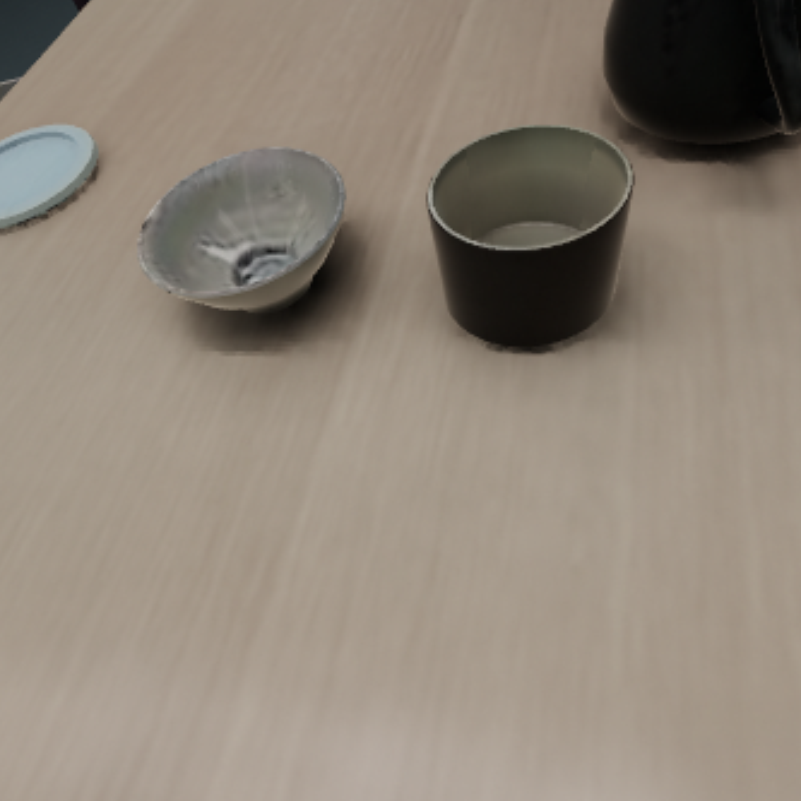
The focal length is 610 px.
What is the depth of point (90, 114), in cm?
32.9
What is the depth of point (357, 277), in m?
0.229
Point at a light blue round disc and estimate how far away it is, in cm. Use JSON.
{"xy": [32, 191], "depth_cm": 29.2}
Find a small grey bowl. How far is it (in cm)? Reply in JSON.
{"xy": [273, 241], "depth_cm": 23.5}
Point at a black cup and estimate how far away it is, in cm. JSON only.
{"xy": [518, 200], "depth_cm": 21.2}
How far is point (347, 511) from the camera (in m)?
0.179
